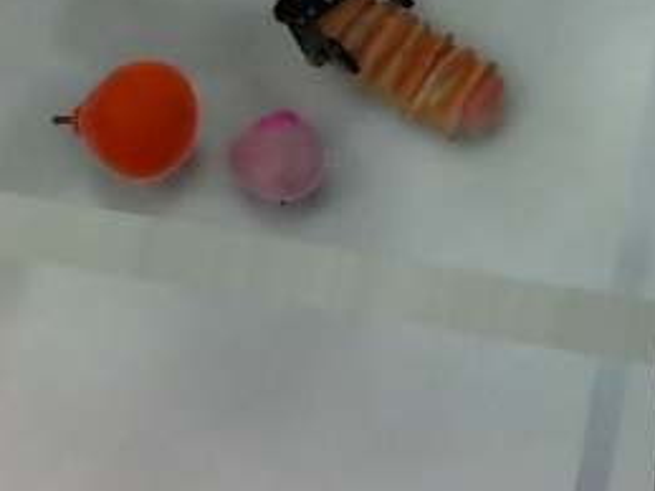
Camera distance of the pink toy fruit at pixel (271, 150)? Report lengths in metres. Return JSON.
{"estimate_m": 4.2}
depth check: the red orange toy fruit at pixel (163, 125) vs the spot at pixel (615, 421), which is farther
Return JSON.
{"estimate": "red orange toy fruit at pixel (163, 125)"}
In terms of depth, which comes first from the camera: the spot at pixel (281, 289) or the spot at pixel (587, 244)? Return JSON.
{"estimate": "spot at pixel (281, 289)"}
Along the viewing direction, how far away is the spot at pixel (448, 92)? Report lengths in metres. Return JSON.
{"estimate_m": 4.2}
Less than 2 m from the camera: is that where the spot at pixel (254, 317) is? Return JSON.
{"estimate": false}
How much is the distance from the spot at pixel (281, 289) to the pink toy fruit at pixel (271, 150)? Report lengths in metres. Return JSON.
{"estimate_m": 1.6}
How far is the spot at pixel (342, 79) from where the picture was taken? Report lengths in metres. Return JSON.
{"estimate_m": 4.3}
